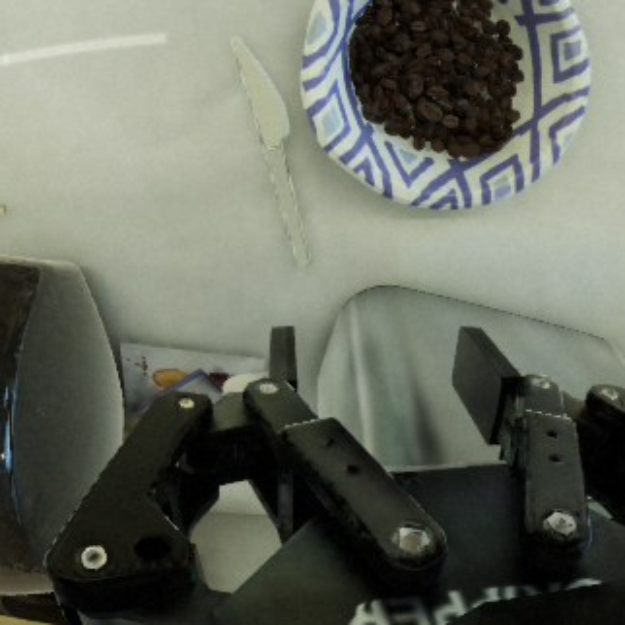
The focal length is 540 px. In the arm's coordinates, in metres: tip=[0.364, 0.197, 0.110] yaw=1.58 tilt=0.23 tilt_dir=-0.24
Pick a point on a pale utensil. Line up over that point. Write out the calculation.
Pale utensil: at (268, 131)
Going straight down, the gripper lands at: (342, 174)
Offset right in the picture ≈ -0.043 m
Offset up in the picture ≈ 0.027 m
Picture right, in the arm's axes = (cos(yaw), sin(yaw)) = (cos(1.58), sin(1.58)) = (-0.009, 1.000)
Picture up, in the arm's axes = (-sin(yaw), cos(yaw)) = (-1.000, -0.009)
Move = offset right × picture right + offset up × picture up = -0.043 × (-0.009, 1.000) + 0.027 × (-1.000, -0.009) = (-0.027, -0.043) m
Target = tip + move = (0.364, 0.197) + (-0.027, -0.043) = (0.337, 0.154) m
Length of the move = √((-0.027)² + (-0.043)²) = 0.051 m
Lined up already (within 0.02 m)? 0.051 ≥ 0.02, so no
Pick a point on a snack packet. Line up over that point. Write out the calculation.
Snack packet: at (144, 383)
Going straight down, the gripper lands at: (342, 174)
Offset right in the picture ≈ -0.141 m
Offset up in the picture ≈ -0.164 m
Picture right, in the arm's axes = (cos(yaw), sin(yaw)) = (cos(1.58), sin(1.58)) = (-0.009, 1.000)
Picture up, in the arm's axes = (-sin(yaw), cos(yaw)) = (-1.000, -0.009)
Move = offset right × picture right + offset up × picture up = -0.141 × (-0.009, 1.000) + (-0.164) × (-1.000, -0.009) = (0.165, -0.140) m
Target = tip + move = (0.364, 0.197) + (0.165, -0.140) = (0.529, 0.057) m
Length of the move = √(0.165² + (-0.140)²) = 0.216 m
Lined up already (within 0.02 m)? 0.216 ≥ 0.02, so no
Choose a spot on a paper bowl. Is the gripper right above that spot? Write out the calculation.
Paper bowl: at (492, 175)
Going straight down, the gripper lands at: (342, 174)
Offset right in the picture ≈ 0.081 m
Offset up in the picture ≈ 0.017 m
Picture right, in the arm's axes = (cos(yaw), sin(yaw)) = (cos(1.58), sin(1.58)) = (-0.009, 1.000)
Picture up, in the arm's axes = (-sin(yaw), cos(yaw)) = (-1.000, -0.009)
Move = offset right × picture right + offset up × picture up = 0.081 × (-0.009, 1.000) + 0.017 × (-1.000, -0.009) = (-0.018, 0.081) m
Target = tip + move = (0.364, 0.197) + (-0.018, 0.081) = (0.346, 0.278) m
Length of the move = √((-0.018)² + 0.081²) = 0.083 m
Lined up (within 0.02 m)? 0.083 ≥ 0.02, so no
